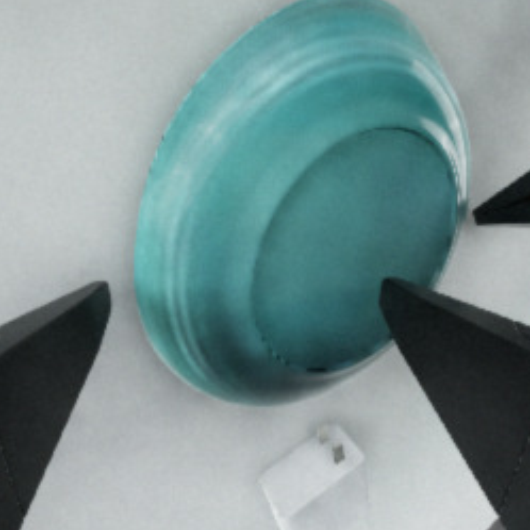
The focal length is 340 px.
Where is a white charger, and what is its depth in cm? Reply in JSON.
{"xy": [328, 479], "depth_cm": 18.8}
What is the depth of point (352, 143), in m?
0.112
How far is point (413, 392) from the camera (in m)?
0.246
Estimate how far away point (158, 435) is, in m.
0.155
